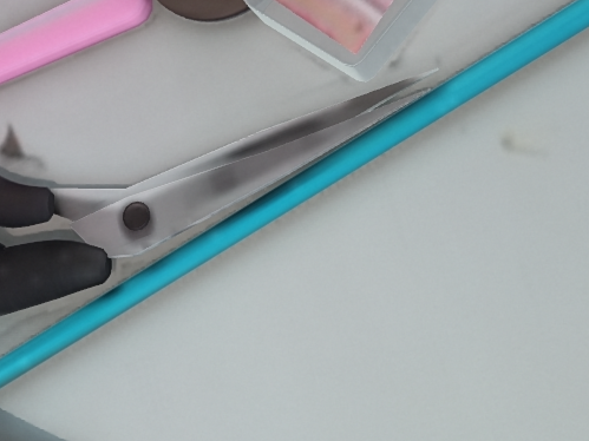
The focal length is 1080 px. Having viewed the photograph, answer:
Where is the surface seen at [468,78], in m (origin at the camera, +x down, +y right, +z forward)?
(-0.046, 0.056, 0.352)

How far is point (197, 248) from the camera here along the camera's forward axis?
14.53 inches

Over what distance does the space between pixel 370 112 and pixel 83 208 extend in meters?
0.109

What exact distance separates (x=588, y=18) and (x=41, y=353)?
217 mm

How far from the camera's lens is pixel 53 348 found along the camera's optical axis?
0.380 m

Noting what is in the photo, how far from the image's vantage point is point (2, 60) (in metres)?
0.397

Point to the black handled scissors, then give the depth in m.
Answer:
(171,215), 0.374 m

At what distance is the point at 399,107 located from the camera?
0.362 m

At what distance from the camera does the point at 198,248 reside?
36.9 centimetres

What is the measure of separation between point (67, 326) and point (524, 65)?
179 millimetres

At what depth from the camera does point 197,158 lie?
0.378 m

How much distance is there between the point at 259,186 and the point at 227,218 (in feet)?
0.051

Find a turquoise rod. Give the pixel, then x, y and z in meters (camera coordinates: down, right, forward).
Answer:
(301,183), at (-0.013, 0.002, 0.362)

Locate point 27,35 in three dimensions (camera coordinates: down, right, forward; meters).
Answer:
(-0.068, -0.099, 0.395)

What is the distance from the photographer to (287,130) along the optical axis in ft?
1.219

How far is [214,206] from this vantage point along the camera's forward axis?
1.216ft
